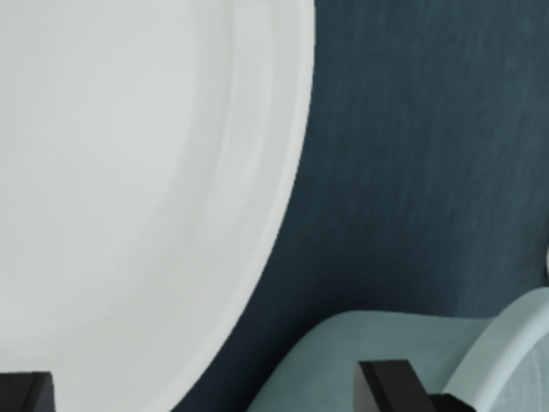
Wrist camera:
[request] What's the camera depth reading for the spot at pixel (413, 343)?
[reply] Around 44.8 cm.
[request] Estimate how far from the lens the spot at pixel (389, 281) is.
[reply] Around 54.4 cm.
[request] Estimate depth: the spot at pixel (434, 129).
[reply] Around 54.8 cm.
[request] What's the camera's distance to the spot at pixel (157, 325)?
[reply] Around 36.8 cm.
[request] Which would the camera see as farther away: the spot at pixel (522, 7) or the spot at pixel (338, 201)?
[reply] The spot at pixel (522, 7).
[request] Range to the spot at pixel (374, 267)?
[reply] Around 52.6 cm.
